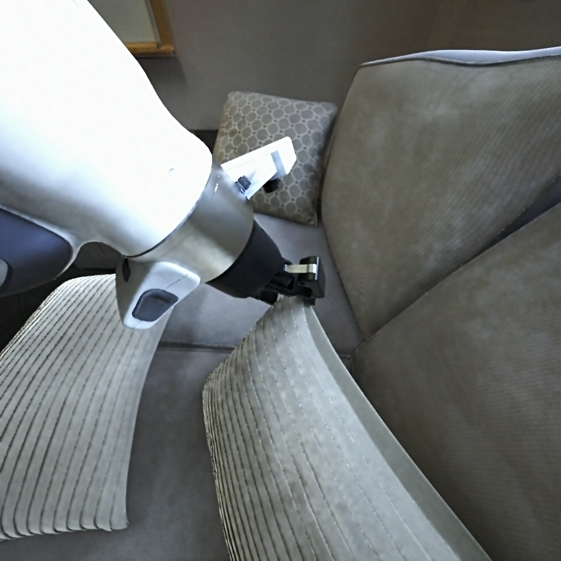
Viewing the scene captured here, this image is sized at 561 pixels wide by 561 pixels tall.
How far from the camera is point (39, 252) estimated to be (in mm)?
100

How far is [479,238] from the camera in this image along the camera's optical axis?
28.2 centimetres

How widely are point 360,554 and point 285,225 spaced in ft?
2.634

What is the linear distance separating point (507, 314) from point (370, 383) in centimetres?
21.7

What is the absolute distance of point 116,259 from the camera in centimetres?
116.6

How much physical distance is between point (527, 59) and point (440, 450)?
1.594 feet

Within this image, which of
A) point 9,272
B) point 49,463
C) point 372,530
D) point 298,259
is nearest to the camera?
point 9,272

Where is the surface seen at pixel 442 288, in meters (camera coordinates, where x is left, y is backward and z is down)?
(-0.222, -0.281, 0.011)

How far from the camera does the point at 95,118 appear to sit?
2.90 inches

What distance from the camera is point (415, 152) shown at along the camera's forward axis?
378 mm

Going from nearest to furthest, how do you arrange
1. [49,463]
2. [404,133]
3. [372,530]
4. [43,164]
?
[43,164] < [372,530] < [49,463] < [404,133]

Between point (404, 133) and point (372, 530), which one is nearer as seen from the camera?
point (372, 530)

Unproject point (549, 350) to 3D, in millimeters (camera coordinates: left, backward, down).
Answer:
(-215, -164, 56)

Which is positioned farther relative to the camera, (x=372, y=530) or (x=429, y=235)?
(x=429, y=235)

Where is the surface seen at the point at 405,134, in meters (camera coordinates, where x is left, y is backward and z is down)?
(-0.249, -0.411, -0.292)

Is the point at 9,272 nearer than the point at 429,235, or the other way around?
the point at 9,272

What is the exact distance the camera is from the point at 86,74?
0.070 meters

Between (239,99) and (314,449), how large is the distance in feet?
3.619

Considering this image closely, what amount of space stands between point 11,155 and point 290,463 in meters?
0.244

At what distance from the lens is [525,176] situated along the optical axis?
0.804 feet

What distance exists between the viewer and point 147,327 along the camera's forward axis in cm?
15.5

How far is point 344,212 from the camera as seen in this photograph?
59.6 centimetres

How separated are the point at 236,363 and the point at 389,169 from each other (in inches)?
18.74
